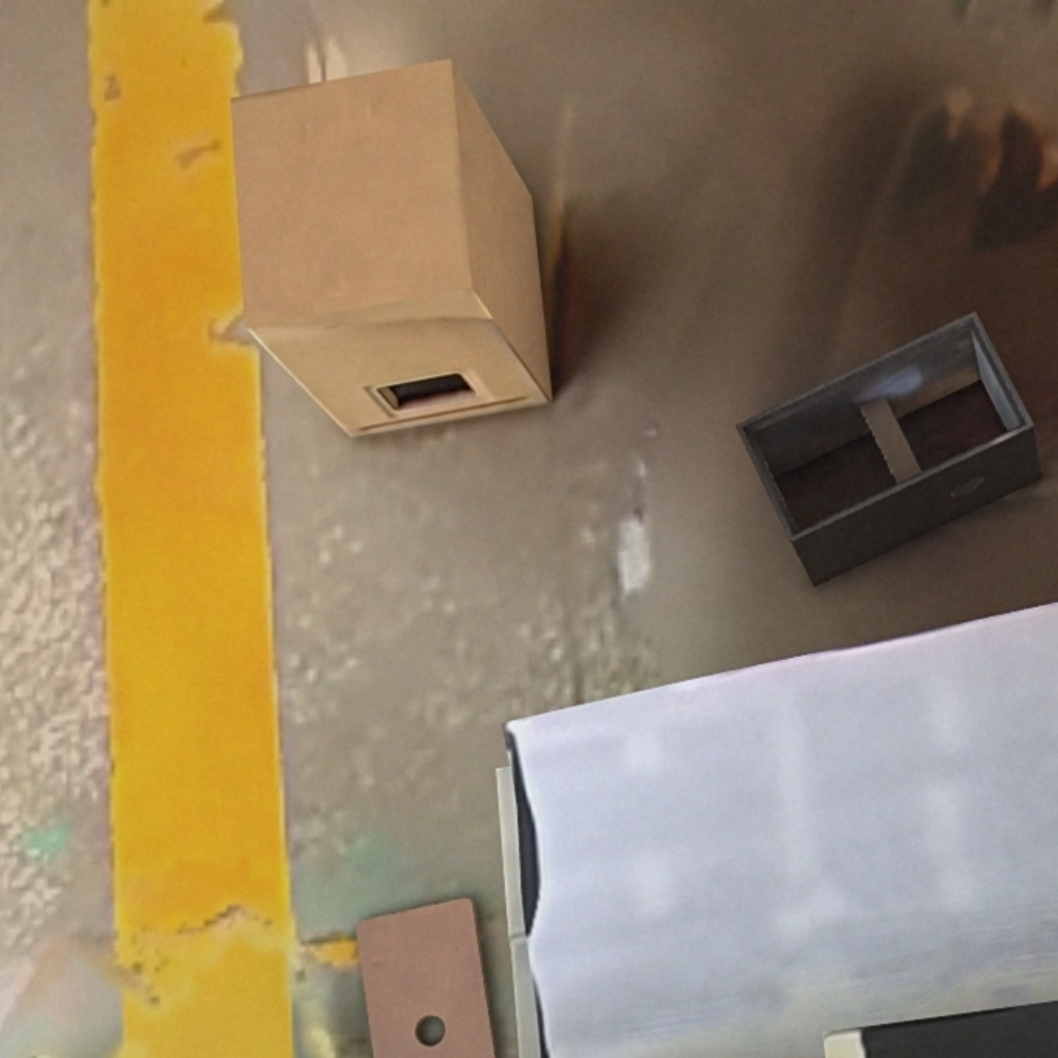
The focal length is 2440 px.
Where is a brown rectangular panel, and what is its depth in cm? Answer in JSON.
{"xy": [415, 982], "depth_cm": 200.5}
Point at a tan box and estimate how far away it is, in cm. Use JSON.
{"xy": [363, 172], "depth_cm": 192.6}
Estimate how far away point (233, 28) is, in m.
2.274
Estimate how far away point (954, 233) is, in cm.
213.3
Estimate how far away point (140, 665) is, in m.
2.118
